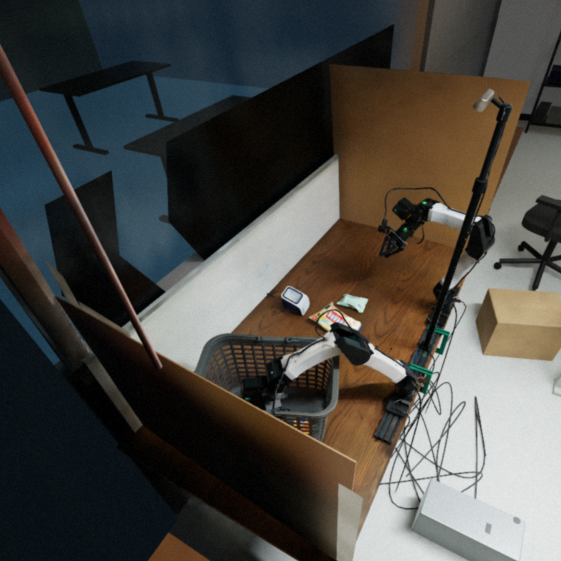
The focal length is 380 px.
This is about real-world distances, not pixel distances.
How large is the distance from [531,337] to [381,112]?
1558mm

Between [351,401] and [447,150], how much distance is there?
121.6cm

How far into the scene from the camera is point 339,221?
2339mm

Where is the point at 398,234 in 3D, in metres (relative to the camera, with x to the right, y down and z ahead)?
(0.476, -0.173, 1.549)

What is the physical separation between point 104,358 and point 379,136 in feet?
5.155

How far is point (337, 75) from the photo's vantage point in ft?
6.135

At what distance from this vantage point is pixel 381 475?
110.7 cm

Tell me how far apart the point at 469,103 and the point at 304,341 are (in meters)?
1.208

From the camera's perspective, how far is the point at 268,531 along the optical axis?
3.324 ft

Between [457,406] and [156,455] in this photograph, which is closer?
[156,455]

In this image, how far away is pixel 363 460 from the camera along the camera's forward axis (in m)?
1.151

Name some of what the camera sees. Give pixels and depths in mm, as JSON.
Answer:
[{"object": "grey plastic basket", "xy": [200, 371], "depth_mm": 1154}]

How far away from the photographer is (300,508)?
2.771 feet

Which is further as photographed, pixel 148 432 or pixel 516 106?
pixel 516 106

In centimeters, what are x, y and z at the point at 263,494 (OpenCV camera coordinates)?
(-4.7, 57.6, 95.5)

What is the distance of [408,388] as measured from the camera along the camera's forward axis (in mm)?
1214

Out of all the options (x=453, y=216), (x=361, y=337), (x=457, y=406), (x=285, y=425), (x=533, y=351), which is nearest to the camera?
(x=285, y=425)

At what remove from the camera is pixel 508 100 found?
1.529 meters
